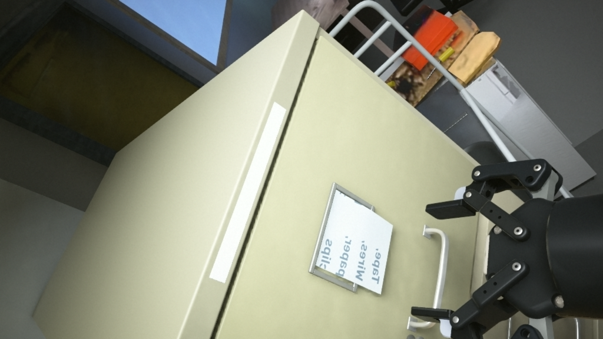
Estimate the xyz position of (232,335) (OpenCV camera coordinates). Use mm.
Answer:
(-49, 119, 290)

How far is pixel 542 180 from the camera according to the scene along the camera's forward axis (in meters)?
0.289

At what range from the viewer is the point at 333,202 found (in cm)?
36.6

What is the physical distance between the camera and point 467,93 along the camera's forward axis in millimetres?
1215

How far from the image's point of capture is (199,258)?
0.298 m

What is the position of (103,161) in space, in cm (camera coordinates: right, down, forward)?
(-73.3, -3.0, 149.8)

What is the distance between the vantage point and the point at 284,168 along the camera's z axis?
0.341 m

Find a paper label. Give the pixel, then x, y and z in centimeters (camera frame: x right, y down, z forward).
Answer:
(347, 229), at (4.2, 5.5, 36.8)

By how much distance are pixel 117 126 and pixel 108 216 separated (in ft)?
3.656

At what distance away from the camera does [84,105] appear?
159.3 cm

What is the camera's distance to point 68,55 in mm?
1706

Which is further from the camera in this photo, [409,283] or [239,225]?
[409,283]

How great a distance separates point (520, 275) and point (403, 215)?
0.549ft

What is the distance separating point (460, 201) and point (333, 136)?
126 mm

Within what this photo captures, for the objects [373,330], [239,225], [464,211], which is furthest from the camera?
[373,330]

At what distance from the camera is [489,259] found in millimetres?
291

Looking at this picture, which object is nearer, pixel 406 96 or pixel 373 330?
pixel 373 330

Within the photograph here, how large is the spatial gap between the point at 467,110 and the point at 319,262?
3.373 ft
